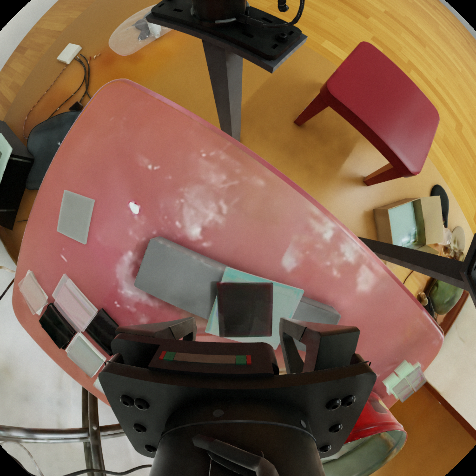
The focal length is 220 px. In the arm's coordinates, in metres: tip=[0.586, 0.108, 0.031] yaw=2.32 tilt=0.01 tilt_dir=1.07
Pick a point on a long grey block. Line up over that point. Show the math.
Long grey block: at (191, 286)
Going straight down, the gripper lands at: (237, 310)
Error right in the picture ≈ -0.042 m
Error up in the picture ≈ 0.020 m
Picture right, in the arm's axes = (cos(yaw), sin(yaw)) = (cos(2.32), sin(2.32)) = (-0.681, 0.732)
Picture up, in the arm's axes = (-sin(yaw), cos(yaw)) = (-0.732, -0.681)
Move = error right × picture right + error up × picture up = -0.042 × (-0.681, 0.732) + 0.020 × (-0.732, -0.681) = (0.014, -0.044) m
Target = tip + move = (0.586, 0.108) + (0.014, -0.044) = (0.600, 0.064) m
Distance to move = √(0.014² + (-0.044)²) = 0.046 m
Lined up already (within 0.02 m)? 0.046 ≥ 0.02, so no
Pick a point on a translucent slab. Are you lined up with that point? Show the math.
Translucent slab: at (401, 387)
Going straight down, the gripper lands at: (237, 310)
Error right in the picture ≈ 0.245 m
Error up in the picture ≈ -0.161 m
Picture right, in the arm's axes = (cos(yaw), sin(yaw)) = (cos(2.32), sin(2.32)) = (-0.681, 0.732)
Picture up, in the arm's axes = (-sin(yaw), cos(yaw)) = (-0.732, -0.681)
Move = error right × picture right + error up × picture up = 0.245 × (-0.681, 0.732) + (-0.161) × (-0.732, -0.681) = (-0.049, 0.289) m
Target = tip + move = (0.586, 0.108) + (-0.049, 0.289) = (0.537, 0.397) m
Distance to move = √((-0.049)² + 0.289²) = 0.293 m
Lined up (within 0.02 m)? 0.293 ≥ 0.02, so no
